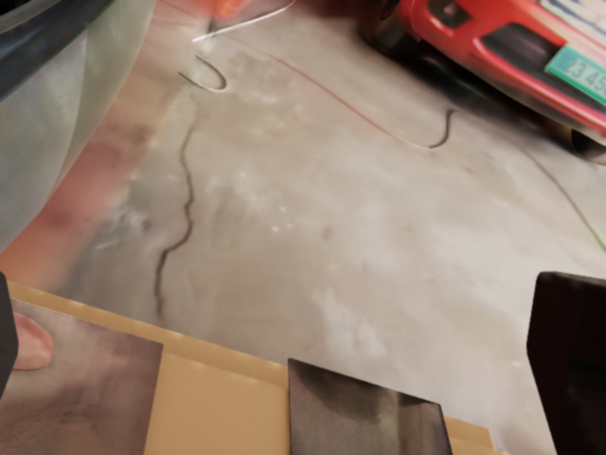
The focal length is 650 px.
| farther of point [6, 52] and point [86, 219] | Point [86, 219]. |
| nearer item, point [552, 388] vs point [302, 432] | Point [552, 388]. |
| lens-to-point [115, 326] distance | 0.314 m. |
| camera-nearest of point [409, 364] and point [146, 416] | Point [146, 416]. |
